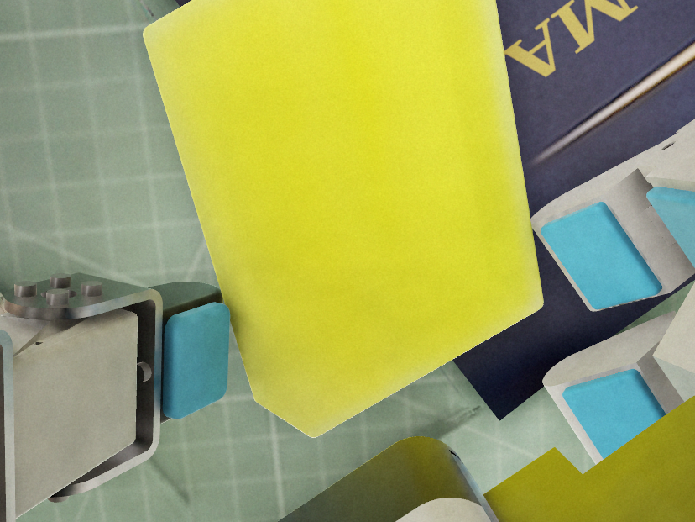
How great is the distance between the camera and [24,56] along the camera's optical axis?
21.3 centimetres

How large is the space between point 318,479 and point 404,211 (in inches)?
3.96

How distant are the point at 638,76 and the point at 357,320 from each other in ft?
0.32

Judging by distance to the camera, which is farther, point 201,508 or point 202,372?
point 201,508

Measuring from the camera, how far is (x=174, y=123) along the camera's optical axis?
0.550 feet

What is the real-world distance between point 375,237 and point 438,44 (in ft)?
0.14

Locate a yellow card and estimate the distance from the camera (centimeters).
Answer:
[365, 94], 17.0 centimeters

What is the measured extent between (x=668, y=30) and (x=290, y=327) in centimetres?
12.1

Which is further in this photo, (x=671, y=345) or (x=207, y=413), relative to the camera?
(x=207, y=413)

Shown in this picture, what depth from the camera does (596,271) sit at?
0.18m

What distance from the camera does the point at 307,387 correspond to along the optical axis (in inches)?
7.50

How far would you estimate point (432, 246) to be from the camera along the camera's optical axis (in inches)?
7.22

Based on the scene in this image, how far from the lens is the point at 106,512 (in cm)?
24.3

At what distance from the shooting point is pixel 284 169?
0.17 metres

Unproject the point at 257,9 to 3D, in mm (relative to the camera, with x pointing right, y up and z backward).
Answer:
(-18, 49, -162)

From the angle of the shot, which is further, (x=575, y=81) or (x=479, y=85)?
(x=575, y=81)

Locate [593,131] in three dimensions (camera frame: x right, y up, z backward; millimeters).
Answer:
(64, 33, -217)

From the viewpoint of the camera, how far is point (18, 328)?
14.3 cm
